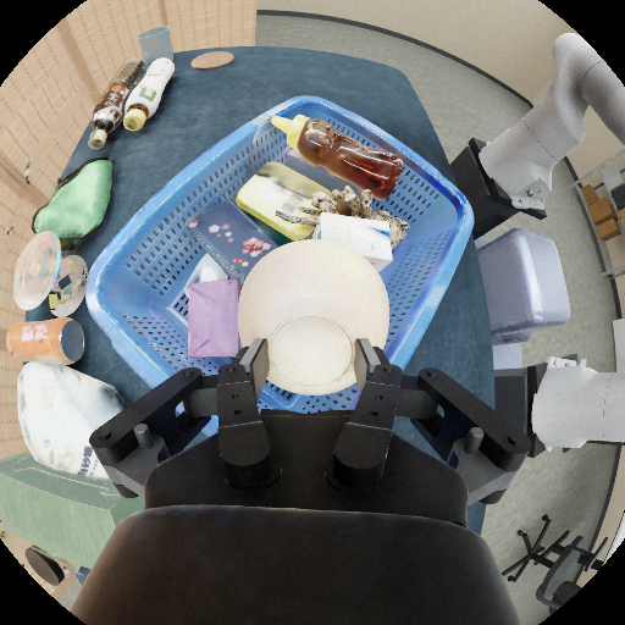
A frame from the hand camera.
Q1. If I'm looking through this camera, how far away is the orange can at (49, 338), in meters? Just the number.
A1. 0.192

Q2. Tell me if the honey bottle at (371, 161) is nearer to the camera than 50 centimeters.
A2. Yes

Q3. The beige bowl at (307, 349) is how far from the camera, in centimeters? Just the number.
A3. 15.3

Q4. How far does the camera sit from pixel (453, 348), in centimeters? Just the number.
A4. 33.4

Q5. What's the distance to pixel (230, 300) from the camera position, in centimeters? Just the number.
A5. 22.7

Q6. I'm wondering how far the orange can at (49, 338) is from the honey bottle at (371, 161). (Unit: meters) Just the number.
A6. 0.395

